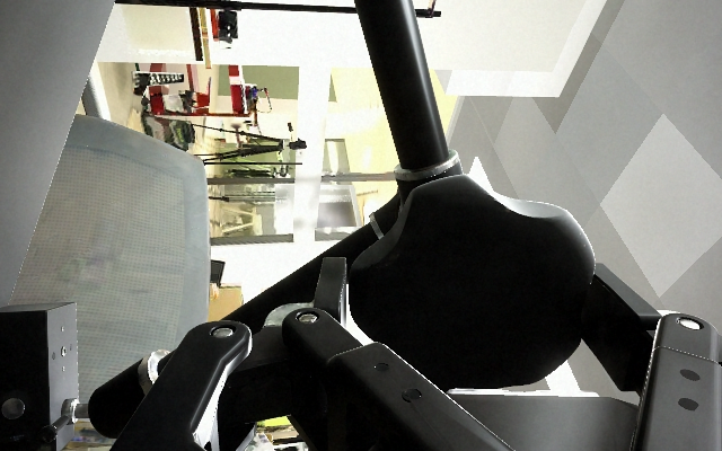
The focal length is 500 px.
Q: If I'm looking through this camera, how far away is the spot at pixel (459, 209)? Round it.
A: Around 5 in.
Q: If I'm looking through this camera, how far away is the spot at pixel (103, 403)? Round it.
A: Around 11 in.
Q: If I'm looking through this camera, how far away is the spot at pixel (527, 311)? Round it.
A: Around 6 in.
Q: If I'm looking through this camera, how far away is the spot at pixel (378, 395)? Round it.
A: Around 3 in.
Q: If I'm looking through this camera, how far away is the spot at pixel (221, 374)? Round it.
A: Around 4 in.
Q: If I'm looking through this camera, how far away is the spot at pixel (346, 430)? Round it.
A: Around 4 in.
